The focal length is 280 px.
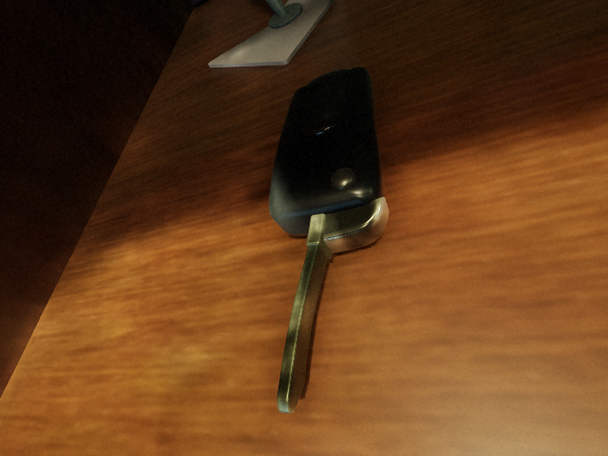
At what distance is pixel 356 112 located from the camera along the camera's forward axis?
79 millimetres

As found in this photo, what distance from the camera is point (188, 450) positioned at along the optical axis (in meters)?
0.07

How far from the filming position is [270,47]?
0.15 metres

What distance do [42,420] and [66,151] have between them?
0.12 metres

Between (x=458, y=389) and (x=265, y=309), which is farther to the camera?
(x=265, y=309)

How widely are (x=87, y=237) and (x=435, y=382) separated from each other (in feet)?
0.50

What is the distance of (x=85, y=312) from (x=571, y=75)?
0.18 metres

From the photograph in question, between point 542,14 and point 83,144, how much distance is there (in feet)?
0.67

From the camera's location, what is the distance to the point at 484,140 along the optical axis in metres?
0.08

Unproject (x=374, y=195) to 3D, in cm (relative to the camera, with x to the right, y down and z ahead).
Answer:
(1.7, -0.8, 6.6)

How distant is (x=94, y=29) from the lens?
0.16m

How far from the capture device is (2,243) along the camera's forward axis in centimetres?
10.7

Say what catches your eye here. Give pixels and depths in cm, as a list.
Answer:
- black flip key [341, 187]: 6.6 cm

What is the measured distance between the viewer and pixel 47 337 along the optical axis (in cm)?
10.5

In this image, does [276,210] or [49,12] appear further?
[49,12]

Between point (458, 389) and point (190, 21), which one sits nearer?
point (458, 389)

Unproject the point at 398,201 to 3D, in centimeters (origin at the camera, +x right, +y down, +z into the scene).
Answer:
(2.7, -0.7, 7.7)

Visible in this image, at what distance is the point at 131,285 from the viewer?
10.2 cm
